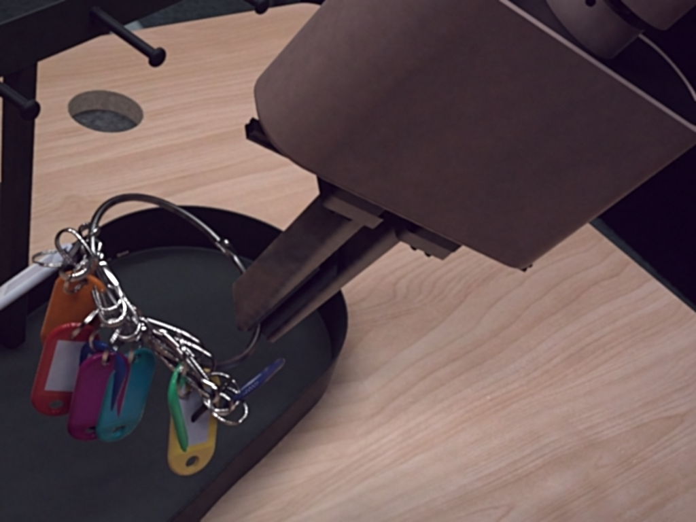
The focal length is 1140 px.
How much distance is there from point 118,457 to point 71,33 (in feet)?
0.66

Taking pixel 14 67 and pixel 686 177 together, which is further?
pixel 686 177

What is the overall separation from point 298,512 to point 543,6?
278 millimetres

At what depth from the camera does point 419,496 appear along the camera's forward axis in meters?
0.57

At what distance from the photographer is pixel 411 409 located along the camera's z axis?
0.62m

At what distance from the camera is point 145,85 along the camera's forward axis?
79.6cm

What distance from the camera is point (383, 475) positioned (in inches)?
22.69

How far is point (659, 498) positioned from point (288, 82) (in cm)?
34.0

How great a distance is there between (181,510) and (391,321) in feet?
0.69

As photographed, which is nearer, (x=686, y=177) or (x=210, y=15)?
(x=686, y=177)

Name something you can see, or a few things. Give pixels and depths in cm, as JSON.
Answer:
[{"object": "large silver key ring", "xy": [109, 389], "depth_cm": 45.4}]

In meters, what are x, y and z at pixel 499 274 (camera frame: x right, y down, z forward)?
(0.097, 0.008, 0.724)

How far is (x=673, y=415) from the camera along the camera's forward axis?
65.9 cm

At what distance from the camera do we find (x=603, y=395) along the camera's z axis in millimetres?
659

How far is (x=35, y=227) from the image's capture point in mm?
659

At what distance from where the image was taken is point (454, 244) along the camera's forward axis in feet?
1.51

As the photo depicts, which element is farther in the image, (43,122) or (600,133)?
(43,122)

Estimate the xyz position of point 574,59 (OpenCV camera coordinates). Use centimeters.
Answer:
(7.6, -6.8, 38.3)
